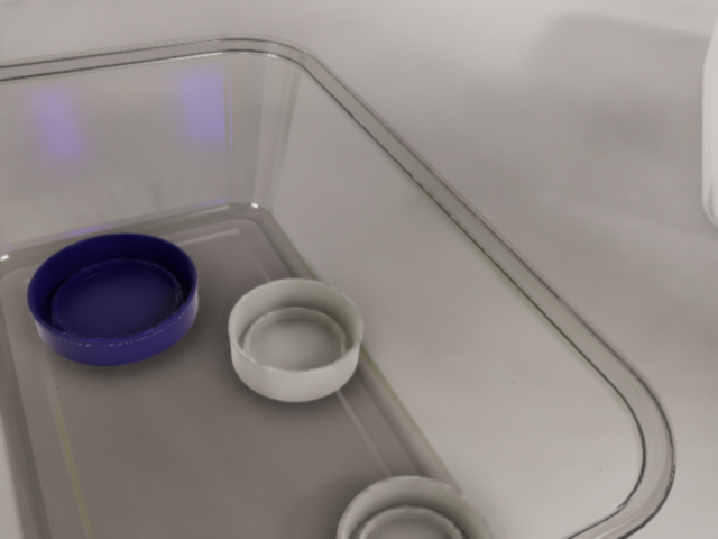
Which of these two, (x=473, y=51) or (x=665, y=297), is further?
(x=473, y=51)

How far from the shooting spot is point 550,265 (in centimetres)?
22.5

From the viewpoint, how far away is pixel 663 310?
0.698ft

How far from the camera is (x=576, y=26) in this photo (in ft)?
1.24

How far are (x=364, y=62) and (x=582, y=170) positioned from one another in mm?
113

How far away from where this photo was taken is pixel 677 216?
0.25 meters

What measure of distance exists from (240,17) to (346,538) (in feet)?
0.92

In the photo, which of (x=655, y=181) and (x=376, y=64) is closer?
(x=655, y=181)

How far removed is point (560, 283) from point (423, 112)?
0.351 ft

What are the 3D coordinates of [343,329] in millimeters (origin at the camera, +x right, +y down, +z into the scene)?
(-4, 16, 191)

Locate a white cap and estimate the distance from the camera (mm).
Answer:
(292, 347), 184 mm

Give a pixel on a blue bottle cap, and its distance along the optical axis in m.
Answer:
[98,284], 0.196 m

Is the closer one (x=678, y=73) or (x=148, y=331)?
(x=148, y=331)

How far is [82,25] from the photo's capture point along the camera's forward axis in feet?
1.09

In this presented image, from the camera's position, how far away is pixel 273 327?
0.19m

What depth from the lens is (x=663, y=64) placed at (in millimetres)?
350

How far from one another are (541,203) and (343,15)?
172 mm

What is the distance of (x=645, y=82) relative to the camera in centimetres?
33.3

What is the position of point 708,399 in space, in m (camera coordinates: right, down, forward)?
(0.090, 0.034, 0.188)
